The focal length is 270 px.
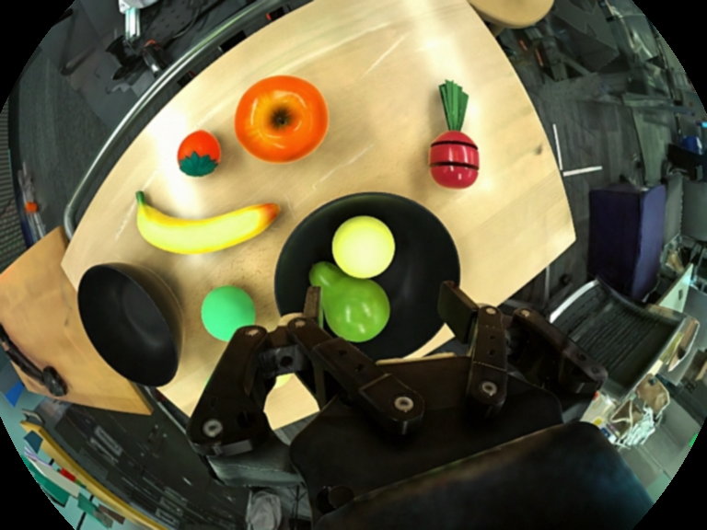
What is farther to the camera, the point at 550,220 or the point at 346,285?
the point at 550,220

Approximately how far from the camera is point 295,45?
206 millimetres

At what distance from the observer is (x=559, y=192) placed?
11.14 inches

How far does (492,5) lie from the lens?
0.258 meters

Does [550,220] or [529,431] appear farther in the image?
[550,220]

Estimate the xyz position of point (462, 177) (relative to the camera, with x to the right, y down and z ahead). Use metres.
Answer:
(0.100, -0.081, 0.220)

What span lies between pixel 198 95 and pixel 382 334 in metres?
0.338

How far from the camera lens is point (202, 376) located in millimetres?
325

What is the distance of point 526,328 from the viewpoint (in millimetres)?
102

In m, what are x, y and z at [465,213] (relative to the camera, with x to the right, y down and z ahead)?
(0.128, -0.060, 0.282)

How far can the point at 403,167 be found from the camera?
260 millimetres

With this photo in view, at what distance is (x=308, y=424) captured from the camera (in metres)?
0.061

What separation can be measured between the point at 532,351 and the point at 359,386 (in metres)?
0.084

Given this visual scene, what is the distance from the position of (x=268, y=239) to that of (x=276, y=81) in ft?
0.535

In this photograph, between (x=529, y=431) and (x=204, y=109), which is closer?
(x=529, y=431)

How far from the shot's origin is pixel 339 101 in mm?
232

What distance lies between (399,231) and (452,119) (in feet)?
0.433
